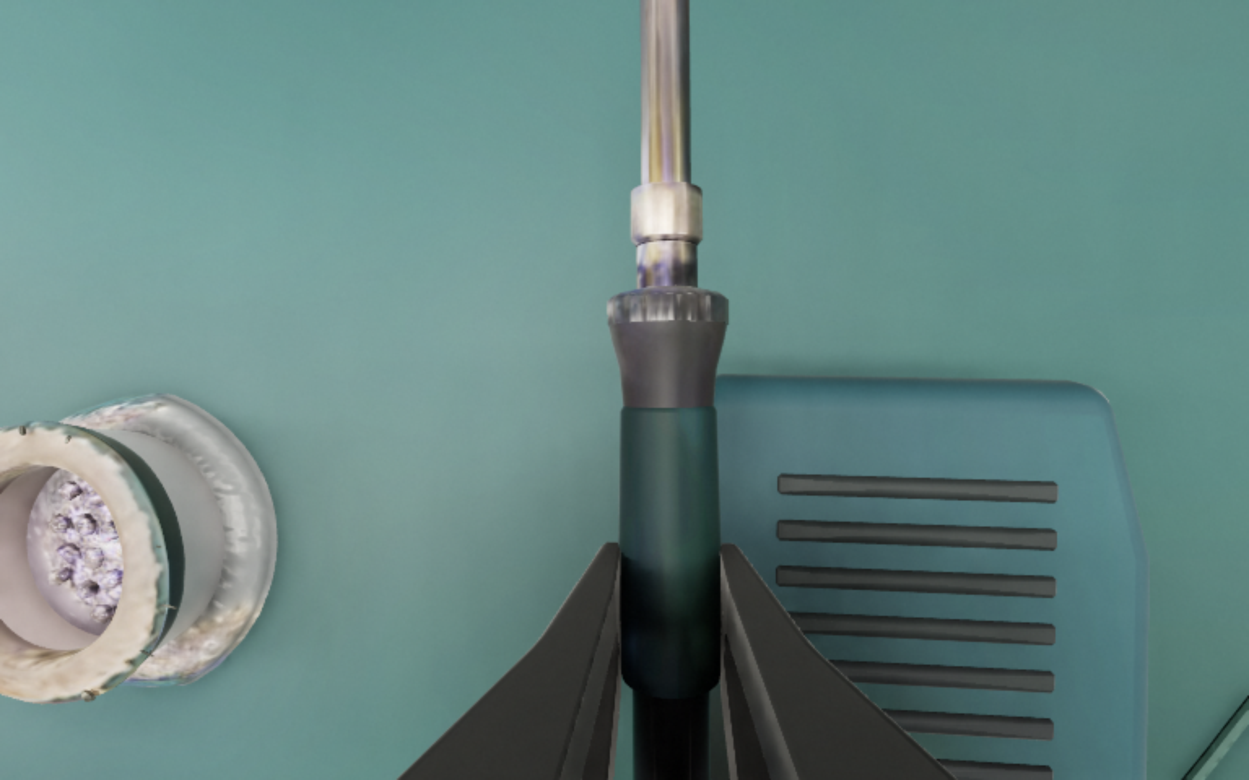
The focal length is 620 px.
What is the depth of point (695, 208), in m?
0.10
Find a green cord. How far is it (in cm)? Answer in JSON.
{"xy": [1197, 769], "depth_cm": 22.3}
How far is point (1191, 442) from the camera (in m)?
0.23
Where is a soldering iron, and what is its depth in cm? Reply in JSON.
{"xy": [678, 520], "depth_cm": 9.9}
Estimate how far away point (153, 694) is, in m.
0.26
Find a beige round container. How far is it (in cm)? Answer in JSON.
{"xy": [174, 563], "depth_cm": 21.1}
